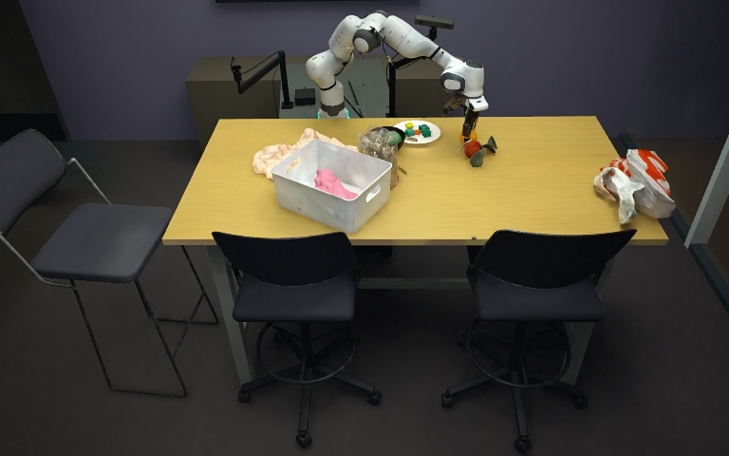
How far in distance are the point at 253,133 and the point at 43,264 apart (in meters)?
1.05

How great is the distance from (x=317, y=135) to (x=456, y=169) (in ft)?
2.15

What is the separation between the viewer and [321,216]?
2.16 meters

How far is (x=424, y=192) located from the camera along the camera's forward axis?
91.78 inches

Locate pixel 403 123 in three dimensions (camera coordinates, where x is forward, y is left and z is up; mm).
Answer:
(2755, -186, 495)

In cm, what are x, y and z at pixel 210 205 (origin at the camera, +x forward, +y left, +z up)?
(229.6, 60.6, 8.8)

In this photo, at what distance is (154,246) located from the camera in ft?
8.15

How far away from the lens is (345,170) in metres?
2.35

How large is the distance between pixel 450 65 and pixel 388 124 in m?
0.45

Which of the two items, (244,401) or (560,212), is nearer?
(560,212)

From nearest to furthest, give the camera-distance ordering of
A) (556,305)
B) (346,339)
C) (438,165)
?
(556,305) → (438,165) → (346,339)

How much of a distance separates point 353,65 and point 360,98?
0.46 meters

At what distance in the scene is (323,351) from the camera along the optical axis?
2815mm

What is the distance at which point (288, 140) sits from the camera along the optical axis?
2.69 metres

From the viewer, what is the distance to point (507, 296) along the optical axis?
223.6 centimetres

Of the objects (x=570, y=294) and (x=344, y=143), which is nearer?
(x=570, y=294)

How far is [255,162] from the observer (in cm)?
248.6
